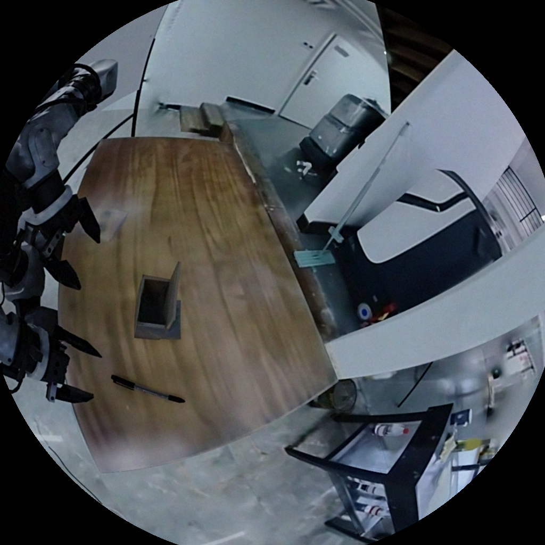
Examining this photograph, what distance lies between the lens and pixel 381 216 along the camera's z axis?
105.2 centimetres

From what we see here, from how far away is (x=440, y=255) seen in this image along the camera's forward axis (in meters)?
0.780

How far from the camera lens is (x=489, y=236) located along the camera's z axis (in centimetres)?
52.9

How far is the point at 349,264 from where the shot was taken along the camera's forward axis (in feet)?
4.177

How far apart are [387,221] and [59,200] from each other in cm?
130.1

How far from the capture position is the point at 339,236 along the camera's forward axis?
3.795 ft

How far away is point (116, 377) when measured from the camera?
0.235 meters

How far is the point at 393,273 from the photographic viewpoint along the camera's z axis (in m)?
1.037

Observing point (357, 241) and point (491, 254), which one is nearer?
point (491, 254)

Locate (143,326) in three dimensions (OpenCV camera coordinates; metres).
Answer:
(-0.188, 0.079, 0.241)

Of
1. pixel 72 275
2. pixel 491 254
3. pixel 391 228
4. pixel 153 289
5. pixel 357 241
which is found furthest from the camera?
pixel 357 241

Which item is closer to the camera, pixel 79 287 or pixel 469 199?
pixel 79 287

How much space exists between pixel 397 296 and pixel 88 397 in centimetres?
132.0

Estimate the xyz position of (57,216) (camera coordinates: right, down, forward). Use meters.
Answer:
(-0.228, -0.059, 0.114)

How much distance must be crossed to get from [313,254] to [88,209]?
1.259 metres

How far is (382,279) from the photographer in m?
1.100

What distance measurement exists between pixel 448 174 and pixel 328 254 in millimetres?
988
